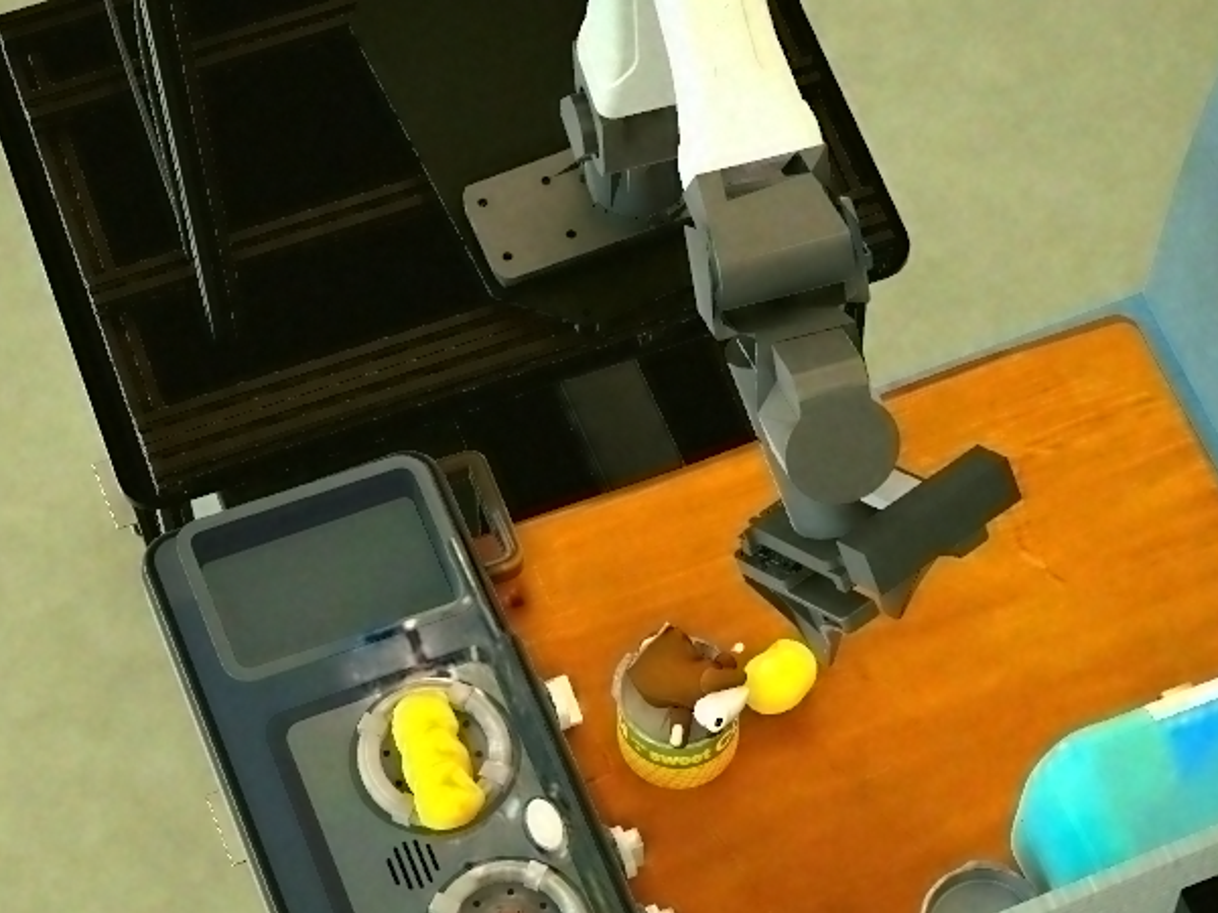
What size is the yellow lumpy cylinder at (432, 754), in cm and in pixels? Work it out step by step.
Physical size ≈ 7.8 cm
Endpoints: (410, 693), (459, 825)
Size in pixels = √((459 - 410)² + (825 - 693)²) = 141 px
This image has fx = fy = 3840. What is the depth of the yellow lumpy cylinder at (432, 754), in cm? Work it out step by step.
Depth = focal length · physical size / size in pixels = 3840 · 7.8 / 141 = 212.4 cm
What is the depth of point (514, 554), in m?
2.132
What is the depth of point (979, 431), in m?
2.208
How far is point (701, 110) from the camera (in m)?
1.841
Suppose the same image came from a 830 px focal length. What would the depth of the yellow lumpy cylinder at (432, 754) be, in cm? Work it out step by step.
Depth = focal length · physical size / size in pixels = 830 · 7.8 / 141 = 45.9 cm
